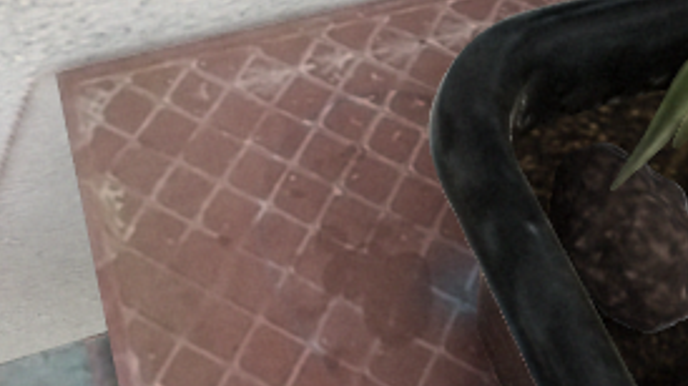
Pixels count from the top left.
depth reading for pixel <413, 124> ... 14.6 inches
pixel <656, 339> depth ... 9.2 inches
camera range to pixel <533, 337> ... 7.3 inches
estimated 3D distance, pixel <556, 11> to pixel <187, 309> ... 7.3 inches
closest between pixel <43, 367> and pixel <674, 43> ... pixel <674, 43>
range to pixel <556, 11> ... 8.9 inches
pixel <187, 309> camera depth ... 12.7 inches
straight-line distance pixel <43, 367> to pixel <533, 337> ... 8.7 inches
